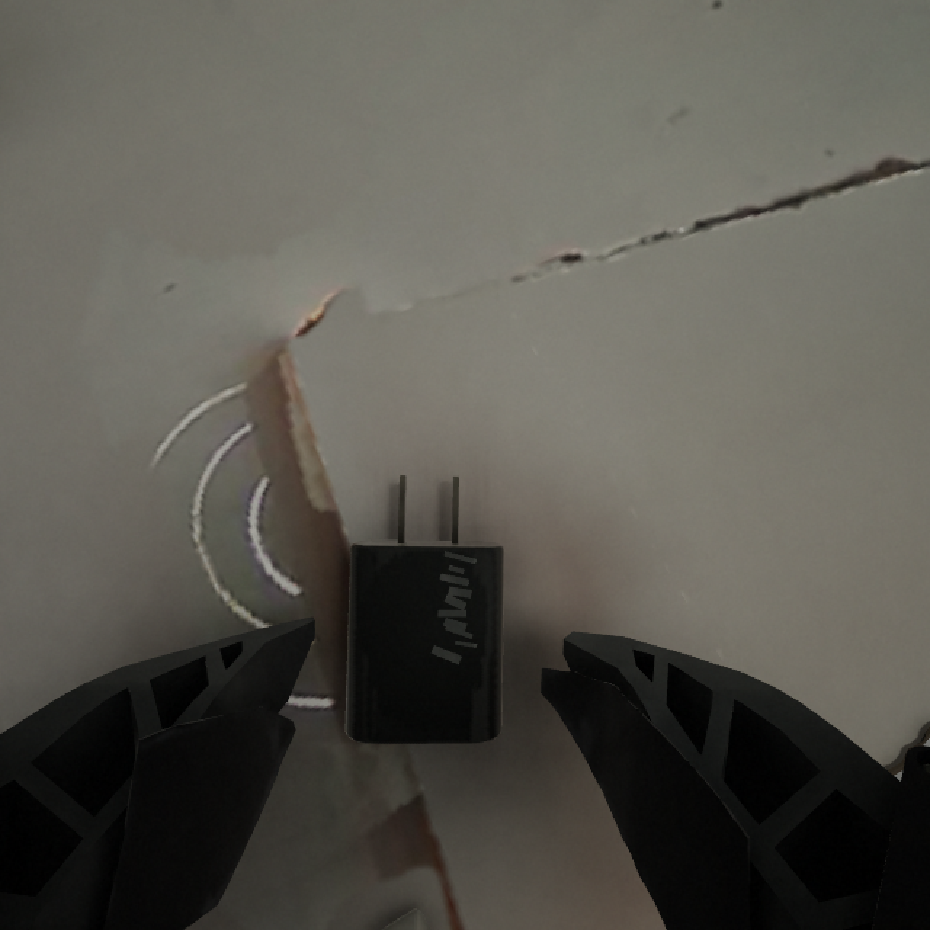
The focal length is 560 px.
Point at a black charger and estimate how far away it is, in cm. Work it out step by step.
Position in the image: (442, 634)
Edges: (348, 609), (504, 611)
Apparent size = √((504 - 348)² + (611 - 609)²) = 156 px
Actual size ≈ 3.5 cm
Depth = focal length · actual size / apparent size = 560 · 3.5 / 156 = 12.6 cm
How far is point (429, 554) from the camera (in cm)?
12.4
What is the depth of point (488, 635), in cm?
12.4
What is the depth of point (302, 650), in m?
0.11
